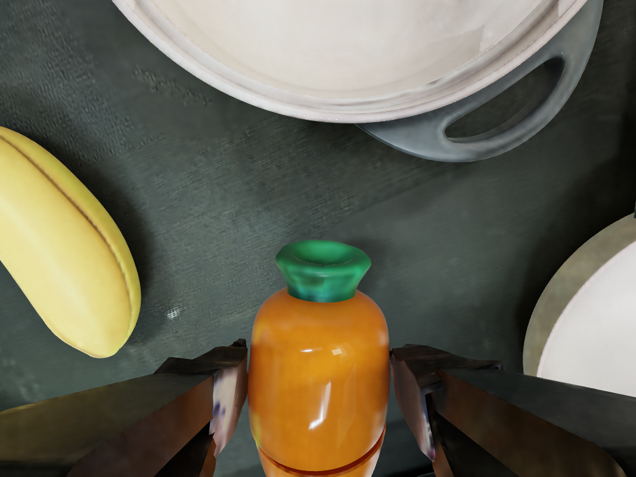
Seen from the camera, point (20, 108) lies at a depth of 14.7cm.
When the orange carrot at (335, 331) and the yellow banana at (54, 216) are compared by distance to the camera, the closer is the orange carrot.
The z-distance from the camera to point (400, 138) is 10.6cm.
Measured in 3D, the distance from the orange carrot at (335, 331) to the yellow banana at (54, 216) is 9.0cm.
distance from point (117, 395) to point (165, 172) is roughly 9.9cm
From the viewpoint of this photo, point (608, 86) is 14.9cm away.
